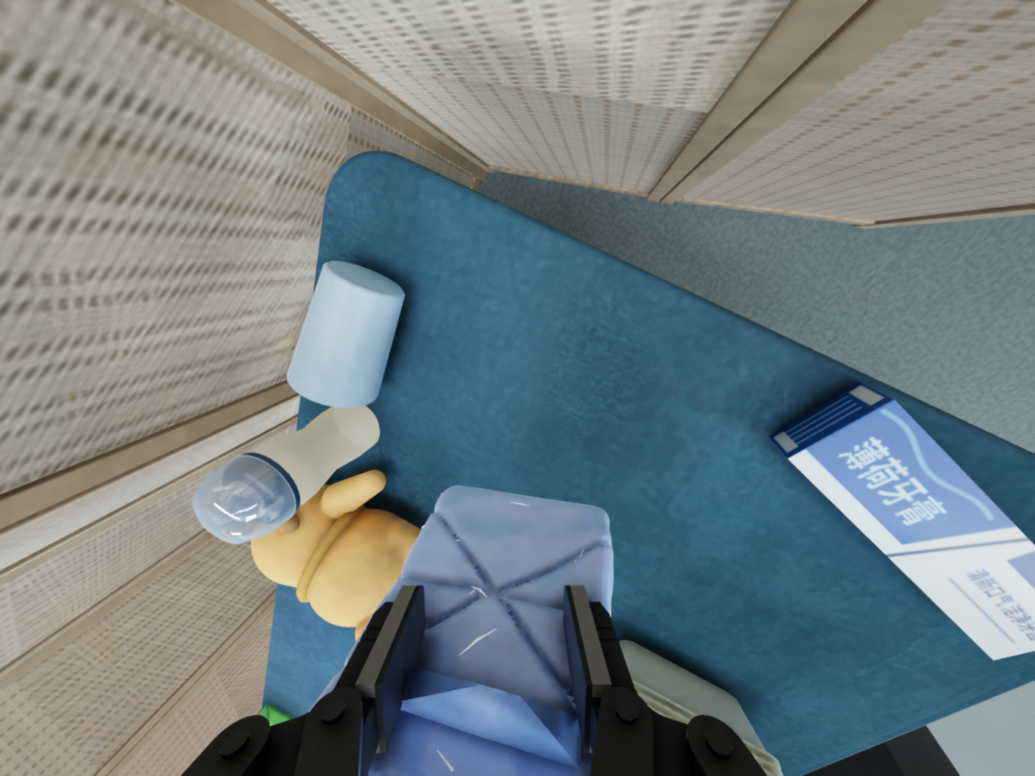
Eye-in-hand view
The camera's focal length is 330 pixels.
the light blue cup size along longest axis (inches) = 4
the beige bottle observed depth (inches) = 9
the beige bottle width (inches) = 2
